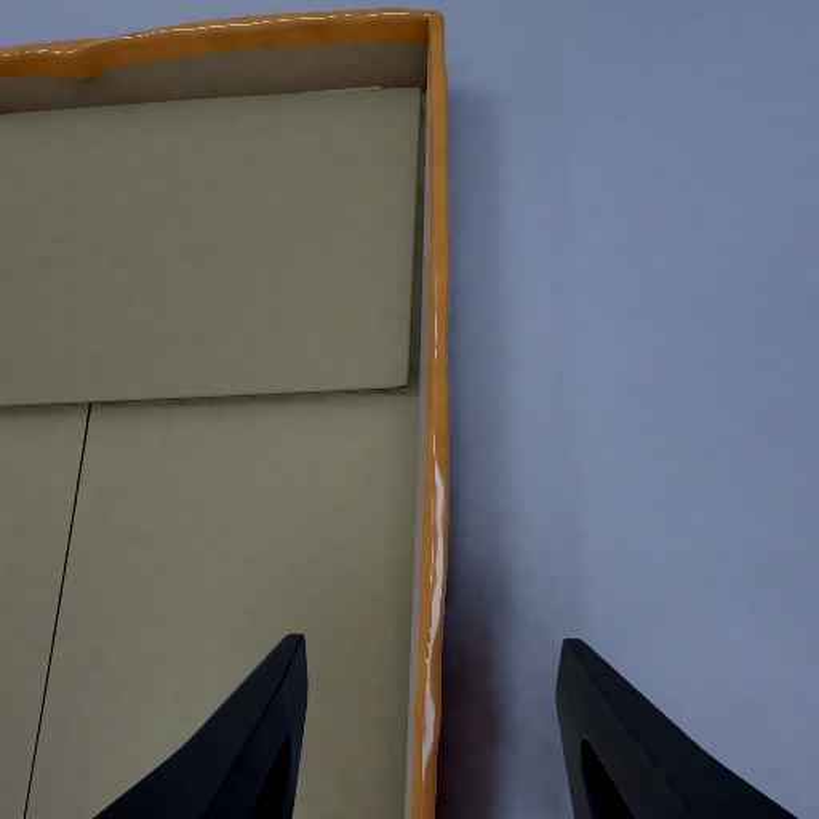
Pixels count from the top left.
Prompt: How far is it, along the gripper's heading, from the fingertips to the surface at column 218, row 207? Tell me briefly.
Response: About 14.9 cm along the axis.

Prompt: If the gripper were to line up with the surface at column 218, row 207, would it shift left or right? Tell me briefly.
Response: Should be left.

Prompt: If I wanted my jaws lined up with the surface at column 322, row 632, how far would I slide sideways? Tell me briefly.
Response: 3.1 cm to the left, more or less.

